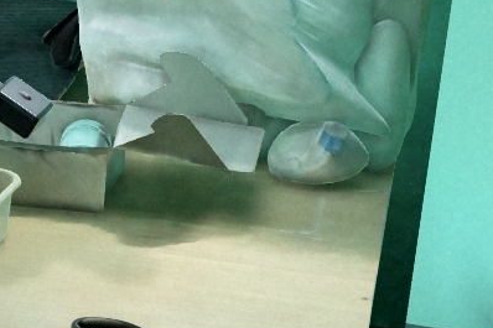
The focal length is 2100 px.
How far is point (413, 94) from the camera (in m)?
2.07
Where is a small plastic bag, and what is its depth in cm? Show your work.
Pixel: (312, 145)
Endpoints: (269, 152), (367, 152)
Size in pixels = 367 − 269 = 98 px
True size ≈ 9.6 cm
Depth = focal length × true size / size in pixels = 2100 × 9.6 / 98 = 205.7 cm
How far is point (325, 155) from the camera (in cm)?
196.2
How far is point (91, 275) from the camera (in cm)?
178.0
